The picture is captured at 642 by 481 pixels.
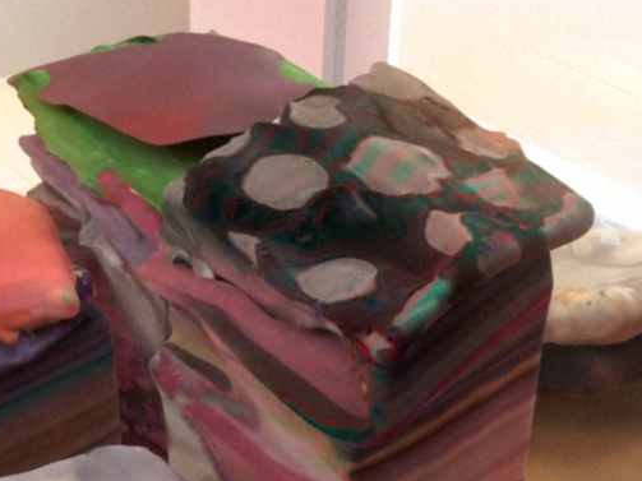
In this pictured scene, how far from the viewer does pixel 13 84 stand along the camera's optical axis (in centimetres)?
102.8

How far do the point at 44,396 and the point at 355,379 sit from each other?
0.241 m

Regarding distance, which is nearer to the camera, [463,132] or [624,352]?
[463,132]

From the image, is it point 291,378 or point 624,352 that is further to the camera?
point 624,352

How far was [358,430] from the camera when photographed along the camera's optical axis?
0.792 meters

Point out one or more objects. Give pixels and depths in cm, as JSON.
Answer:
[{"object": "black polka dot shirt", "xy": [346, 236], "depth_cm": 85.1}]

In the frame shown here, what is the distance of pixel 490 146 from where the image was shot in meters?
0.929

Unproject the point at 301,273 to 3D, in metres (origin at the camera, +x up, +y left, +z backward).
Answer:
(-0.019, 0.011, -0.834)

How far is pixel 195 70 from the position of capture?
1019 millimetres

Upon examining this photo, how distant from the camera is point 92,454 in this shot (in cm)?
87.5

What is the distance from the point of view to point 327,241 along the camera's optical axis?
851mm

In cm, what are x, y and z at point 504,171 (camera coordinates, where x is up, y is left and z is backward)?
(4.3, -11.4, -89.0)

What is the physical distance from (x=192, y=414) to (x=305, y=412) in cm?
14.3

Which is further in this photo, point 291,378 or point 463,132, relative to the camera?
point 463,132

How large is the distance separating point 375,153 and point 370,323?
14.1 centimetres

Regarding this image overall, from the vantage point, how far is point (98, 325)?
0.953 meters

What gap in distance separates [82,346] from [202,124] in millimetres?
169

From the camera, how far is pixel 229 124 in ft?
3.172
